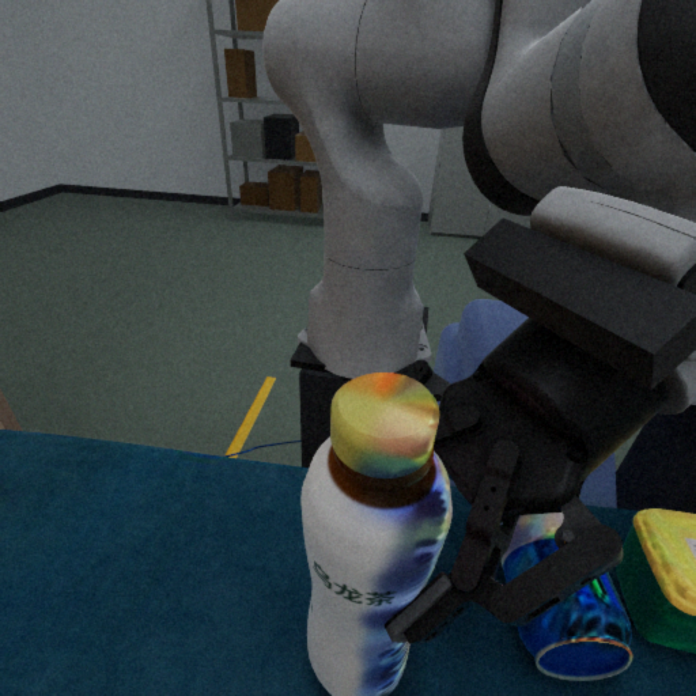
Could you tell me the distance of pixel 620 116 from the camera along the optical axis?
0.17 metres

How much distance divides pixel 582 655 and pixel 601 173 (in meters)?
0.28

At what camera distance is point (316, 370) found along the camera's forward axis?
538 millimetres

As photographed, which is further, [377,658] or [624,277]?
[377,658]

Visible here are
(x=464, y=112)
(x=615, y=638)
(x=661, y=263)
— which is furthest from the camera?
(x=464, y=112)

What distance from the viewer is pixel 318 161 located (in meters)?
0.43

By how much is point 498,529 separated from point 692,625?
0.19 metres

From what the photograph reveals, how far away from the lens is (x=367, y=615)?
0.604 ft

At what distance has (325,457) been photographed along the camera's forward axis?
17.4 cm

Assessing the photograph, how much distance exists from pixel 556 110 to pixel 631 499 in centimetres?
64.8

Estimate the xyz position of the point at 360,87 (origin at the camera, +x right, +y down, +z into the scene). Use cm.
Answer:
(1.2, -23.3, 37.0)

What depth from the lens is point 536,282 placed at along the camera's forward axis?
6.58 inches

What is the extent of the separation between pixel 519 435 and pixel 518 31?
0.24 metres

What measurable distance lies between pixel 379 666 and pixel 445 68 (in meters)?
0.41

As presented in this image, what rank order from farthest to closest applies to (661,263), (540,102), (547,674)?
1. (547,674)
2. (540,102)
3. (661,263)

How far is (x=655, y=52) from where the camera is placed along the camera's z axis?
0.15 m

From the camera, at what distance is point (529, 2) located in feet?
0.81

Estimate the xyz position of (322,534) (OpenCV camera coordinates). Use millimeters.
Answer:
(-10, 74, 164)

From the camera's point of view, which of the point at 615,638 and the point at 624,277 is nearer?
the point at 624,277

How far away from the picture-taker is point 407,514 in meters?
0.15

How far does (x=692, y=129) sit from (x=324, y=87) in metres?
0.32

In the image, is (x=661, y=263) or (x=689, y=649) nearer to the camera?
(x=661, y=263)

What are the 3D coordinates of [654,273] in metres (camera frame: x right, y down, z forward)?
(0.107, -0.026, 0.145)
